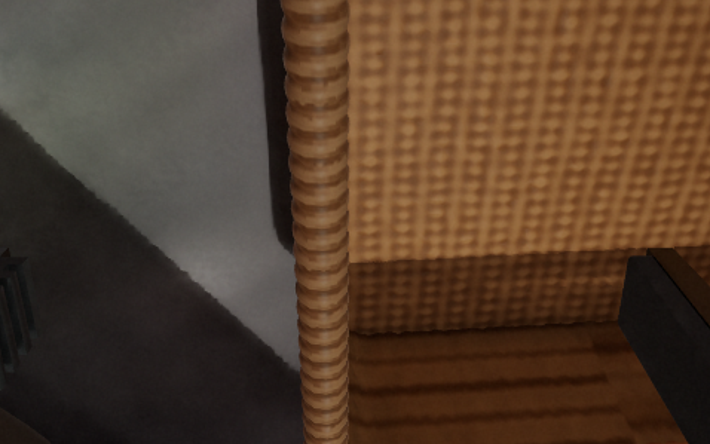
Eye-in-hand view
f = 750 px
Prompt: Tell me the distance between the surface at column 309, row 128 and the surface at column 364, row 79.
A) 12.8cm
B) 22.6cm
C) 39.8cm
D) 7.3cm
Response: A

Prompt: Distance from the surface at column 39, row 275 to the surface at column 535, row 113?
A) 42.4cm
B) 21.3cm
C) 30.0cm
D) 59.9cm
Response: B

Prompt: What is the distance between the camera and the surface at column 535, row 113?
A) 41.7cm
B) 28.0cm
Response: B

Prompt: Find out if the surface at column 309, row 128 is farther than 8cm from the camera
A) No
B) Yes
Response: B

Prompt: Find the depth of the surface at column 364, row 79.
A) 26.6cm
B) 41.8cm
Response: A

